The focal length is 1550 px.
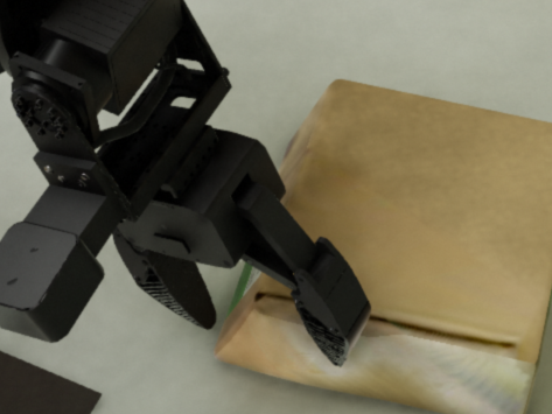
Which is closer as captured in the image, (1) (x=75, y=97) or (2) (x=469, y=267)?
(1) (x=75, y=97)

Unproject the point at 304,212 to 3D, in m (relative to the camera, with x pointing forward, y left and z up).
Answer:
(0.929, -0.017, -0.004)

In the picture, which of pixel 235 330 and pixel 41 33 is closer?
pixel 41 33

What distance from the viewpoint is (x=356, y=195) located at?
939 mm

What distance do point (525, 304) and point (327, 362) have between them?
0.389 ft

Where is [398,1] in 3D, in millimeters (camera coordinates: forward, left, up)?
(1153, -91, 153)

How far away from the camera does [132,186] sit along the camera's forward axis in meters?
0.779

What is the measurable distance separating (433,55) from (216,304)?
10.64 inches

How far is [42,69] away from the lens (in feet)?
2.347

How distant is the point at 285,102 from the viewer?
42.77 inches

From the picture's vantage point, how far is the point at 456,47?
1.124 metres

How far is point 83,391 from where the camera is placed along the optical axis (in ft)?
3.050

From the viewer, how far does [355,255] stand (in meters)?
0.909

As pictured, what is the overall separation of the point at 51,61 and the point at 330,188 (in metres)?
0.268

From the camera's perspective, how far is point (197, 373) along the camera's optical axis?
94.1 centimetres

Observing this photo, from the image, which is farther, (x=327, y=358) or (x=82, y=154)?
(x=327, y=358)

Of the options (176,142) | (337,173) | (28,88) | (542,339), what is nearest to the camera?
(28,88)

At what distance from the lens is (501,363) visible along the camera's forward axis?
870mm

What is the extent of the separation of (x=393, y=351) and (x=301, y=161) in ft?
0.479

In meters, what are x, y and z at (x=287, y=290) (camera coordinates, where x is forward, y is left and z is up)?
(0.892, -0.007, -0.048)

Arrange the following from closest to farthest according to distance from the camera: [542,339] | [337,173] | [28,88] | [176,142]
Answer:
[28,88]
[176,142]
[542,339]
[337,173]

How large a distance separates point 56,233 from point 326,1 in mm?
468

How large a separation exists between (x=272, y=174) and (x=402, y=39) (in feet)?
1.131
